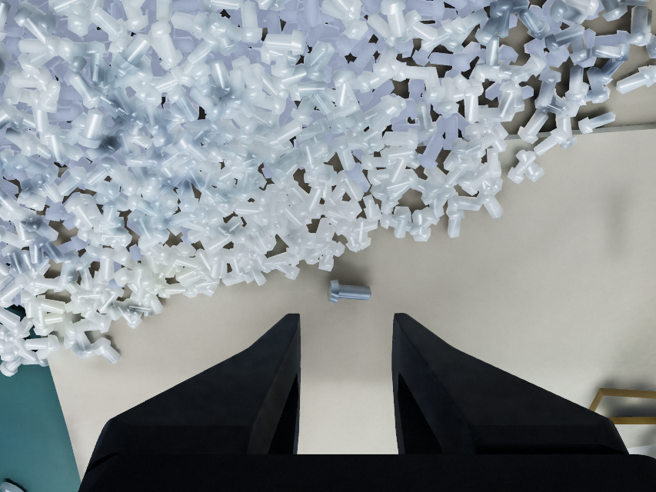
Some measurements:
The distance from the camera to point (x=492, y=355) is 19.5 centimetres.
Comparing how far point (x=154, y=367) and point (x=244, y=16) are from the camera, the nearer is point (x=244, y=16).
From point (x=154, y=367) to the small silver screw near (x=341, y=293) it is 5.5 centimetres.
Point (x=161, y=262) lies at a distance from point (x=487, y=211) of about 7.6 centimetres.
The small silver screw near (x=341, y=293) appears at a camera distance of 18.1 centimetres.
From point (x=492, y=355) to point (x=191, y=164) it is 9.1 centimetres.
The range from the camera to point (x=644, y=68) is 15.9 centimetres.
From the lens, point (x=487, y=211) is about 17.5 centimetres away.
